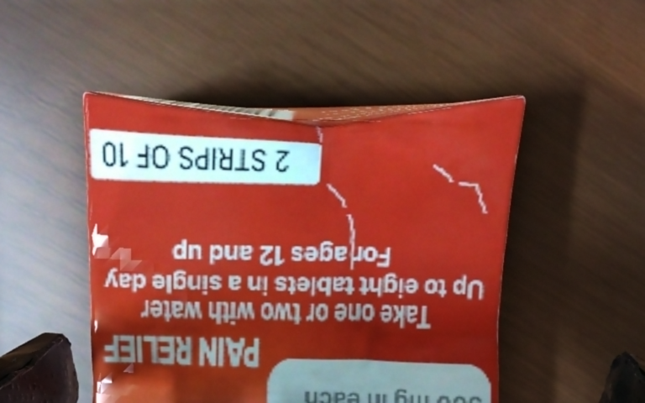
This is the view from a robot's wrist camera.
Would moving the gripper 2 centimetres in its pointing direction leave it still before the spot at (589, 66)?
Yep
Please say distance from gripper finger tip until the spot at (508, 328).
Roughly 4.8 centimetres
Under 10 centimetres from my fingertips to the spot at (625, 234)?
Yep
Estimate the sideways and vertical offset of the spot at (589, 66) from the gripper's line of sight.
5.2 centimetres to the right, 4.2 centimetres up
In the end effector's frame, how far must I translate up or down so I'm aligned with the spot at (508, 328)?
1.2 centimetres down
